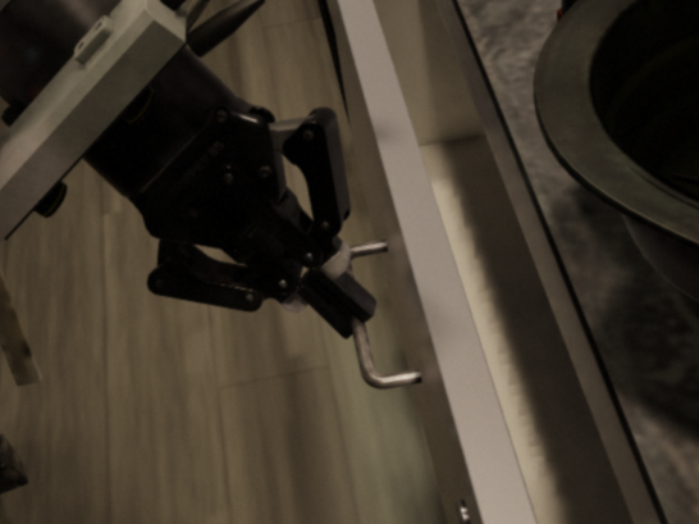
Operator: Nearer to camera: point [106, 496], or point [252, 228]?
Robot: point [252, 228]
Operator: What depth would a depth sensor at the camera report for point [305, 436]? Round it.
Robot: 158 centimetres
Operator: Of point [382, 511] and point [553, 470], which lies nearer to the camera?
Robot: point [553, 470]
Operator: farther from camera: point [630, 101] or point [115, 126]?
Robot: point [115, 126]
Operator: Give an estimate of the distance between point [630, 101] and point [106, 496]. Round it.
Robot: 116 centimetres
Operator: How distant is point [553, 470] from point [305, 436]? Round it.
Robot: 90 centimetres
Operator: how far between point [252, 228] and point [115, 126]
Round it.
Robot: 10 centimetres
